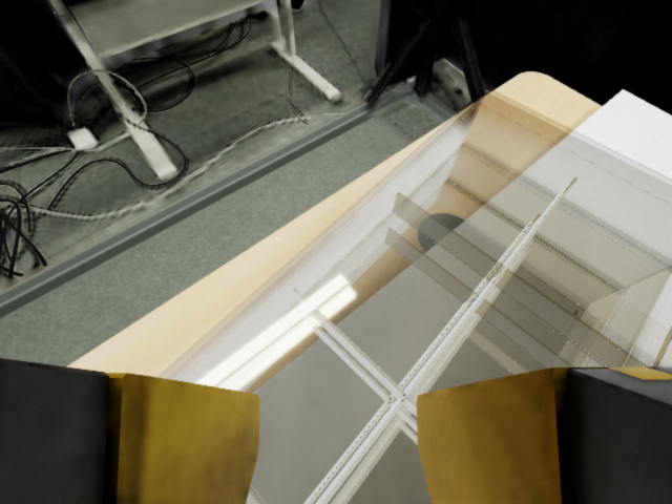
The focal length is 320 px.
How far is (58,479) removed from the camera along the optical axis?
0.075 feet

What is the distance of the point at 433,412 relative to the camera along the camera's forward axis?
68 mm

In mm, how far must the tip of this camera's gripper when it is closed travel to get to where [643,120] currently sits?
405

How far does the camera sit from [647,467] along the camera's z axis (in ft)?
0.07

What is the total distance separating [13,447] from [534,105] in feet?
1.44

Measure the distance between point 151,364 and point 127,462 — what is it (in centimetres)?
23.1

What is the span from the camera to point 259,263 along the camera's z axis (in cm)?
25.9

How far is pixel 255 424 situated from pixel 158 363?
0.18 m

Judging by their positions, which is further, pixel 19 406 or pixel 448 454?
pixel 448 454

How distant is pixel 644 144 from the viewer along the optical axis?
291mm

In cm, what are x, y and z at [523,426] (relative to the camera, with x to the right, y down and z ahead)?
(2.0, 1.8, 3.3)

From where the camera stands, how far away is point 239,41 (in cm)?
159.0

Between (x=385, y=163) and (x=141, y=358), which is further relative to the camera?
(x=385, y=163)

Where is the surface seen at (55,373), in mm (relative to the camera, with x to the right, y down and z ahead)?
(-20, 9, 23)

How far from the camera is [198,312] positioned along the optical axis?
240mm

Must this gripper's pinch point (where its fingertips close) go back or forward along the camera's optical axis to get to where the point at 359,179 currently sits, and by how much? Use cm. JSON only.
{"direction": "forward", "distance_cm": 21.7}

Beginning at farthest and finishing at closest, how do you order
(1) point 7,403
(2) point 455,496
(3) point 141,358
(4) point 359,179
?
(4) point 359,179
(3) point 141,358
(2) point 455,496
(1) point 7,403

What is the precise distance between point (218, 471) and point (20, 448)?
3.9 cm

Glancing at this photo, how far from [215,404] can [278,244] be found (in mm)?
221

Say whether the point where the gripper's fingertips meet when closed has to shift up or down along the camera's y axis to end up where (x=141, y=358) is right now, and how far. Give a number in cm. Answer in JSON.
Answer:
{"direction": "down", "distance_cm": 3.2}

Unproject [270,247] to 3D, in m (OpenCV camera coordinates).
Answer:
(-0.055, -0.004, 0.266)

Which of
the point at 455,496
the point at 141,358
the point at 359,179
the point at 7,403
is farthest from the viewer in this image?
the point at 359,179

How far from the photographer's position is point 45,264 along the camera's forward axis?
1.03 meters

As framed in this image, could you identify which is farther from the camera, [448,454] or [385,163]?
[385,163]

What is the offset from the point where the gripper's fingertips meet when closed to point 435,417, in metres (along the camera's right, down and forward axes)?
(0.020, -0.008, -0.016)

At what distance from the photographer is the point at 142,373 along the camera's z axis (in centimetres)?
22.0
